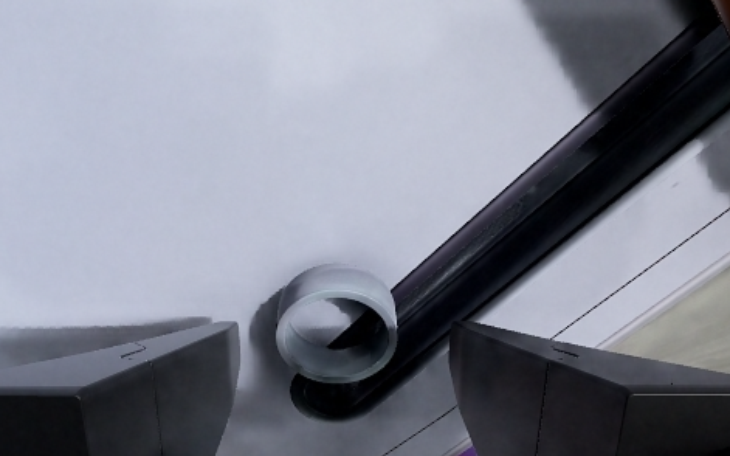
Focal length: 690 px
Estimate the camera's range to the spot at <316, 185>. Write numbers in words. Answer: six inches
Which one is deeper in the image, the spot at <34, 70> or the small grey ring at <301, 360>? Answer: the small grey ring at <301, 360>
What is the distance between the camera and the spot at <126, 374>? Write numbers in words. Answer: three inches
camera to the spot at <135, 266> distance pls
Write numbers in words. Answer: six inches
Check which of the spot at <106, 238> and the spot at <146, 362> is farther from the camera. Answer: the spot at <106, 238>
